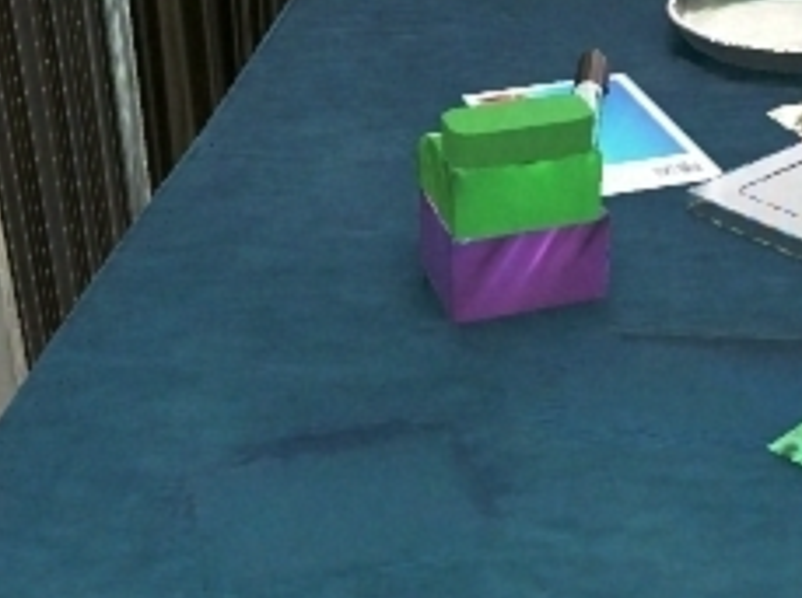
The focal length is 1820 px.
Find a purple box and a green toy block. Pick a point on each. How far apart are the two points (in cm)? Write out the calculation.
Purple box: at (579, 260), depth ~ 75.7 cm
Green toy block: at (520, 183), depth ~ 72.9 cm
Gap across the image ~ 3.9 cm
Depth gap = 75.7 - 72.9 = 2.8 cm
Total distance = sqrt(gap across the image**2 + depth gap**2) = sqrt(3.9**2 + 2.8**2) = 4.8 cm
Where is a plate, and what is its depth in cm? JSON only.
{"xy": [775, 8], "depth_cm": 102.8}
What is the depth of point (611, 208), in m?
0.842
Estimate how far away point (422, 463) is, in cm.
68.0
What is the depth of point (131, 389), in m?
0.737
